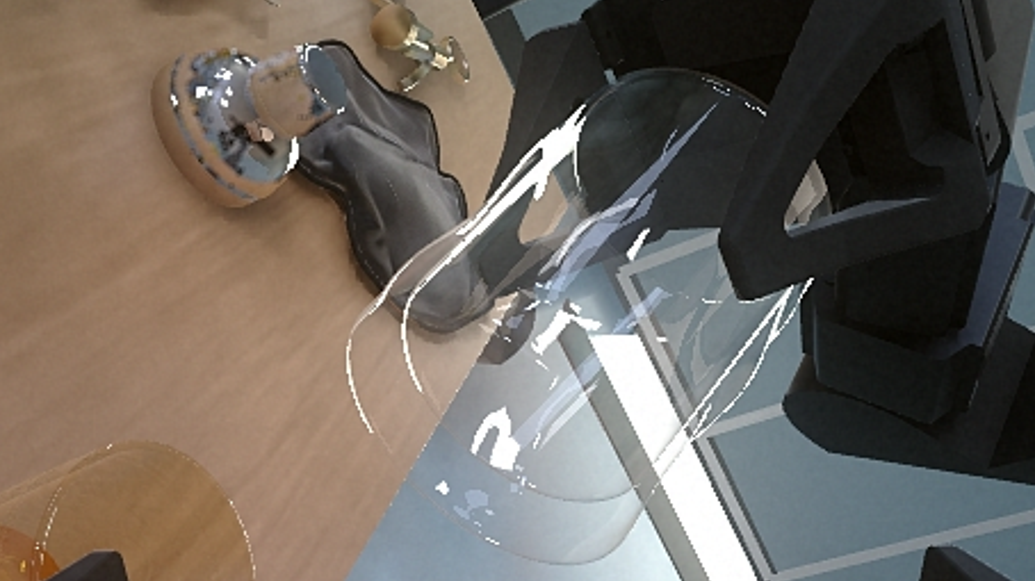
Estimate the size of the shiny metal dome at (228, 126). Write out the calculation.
Real size ≈ 8.5 cm
Edge pixels: (157, 130), (325, 122)
Apparent size = √((325 - 157)² + (130 - 122)²) = 168 px
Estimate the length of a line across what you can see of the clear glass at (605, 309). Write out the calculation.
Real size ≈ 6.1 cm
Edge pixels: (484, 203), (722, 412)
Apparent size = √((722 - 484)² + (412 - 203)²) = 317 px
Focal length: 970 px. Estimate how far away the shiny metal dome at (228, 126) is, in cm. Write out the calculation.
Depth = focal length × real size / apparent size = 970 × 8.5 / 168 = 49.1 cm
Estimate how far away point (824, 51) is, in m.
0.193
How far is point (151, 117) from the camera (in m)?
0.496
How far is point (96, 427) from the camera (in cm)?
39.3
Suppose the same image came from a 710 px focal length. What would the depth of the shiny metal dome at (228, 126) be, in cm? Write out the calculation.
Depth = focal length × real size / apparent size = 710 × 8.5 / 168 = 35.9 cm
